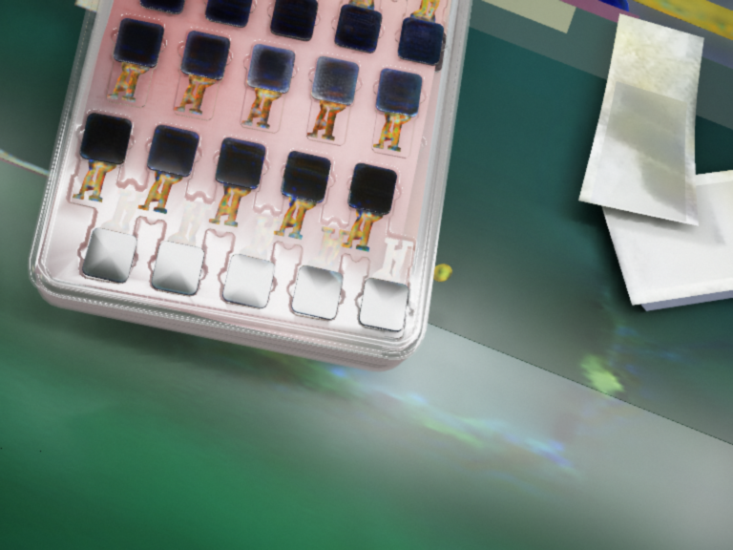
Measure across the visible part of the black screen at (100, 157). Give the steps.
Actual size ≈ 3.3 cm
Edge pixels: (80, 154), (123, 162)
Size in pixels = √((123 − 80)² + (162 − 154)²) = 44 px
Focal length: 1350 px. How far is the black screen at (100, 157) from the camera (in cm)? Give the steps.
Distance from the camera = focal length × actual size ÷ size in pixels = 1350 × 3.3 ÷ 44 = 101.2 cm
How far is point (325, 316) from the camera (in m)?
1.008
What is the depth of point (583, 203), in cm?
114.7
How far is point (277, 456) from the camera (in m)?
1.045
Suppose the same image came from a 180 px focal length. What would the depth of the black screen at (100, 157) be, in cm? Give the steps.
Distance from the camera = focal length × actual size ÷ size in pixels = 180 × 3.3 ÷ 44 = 13.5 cm
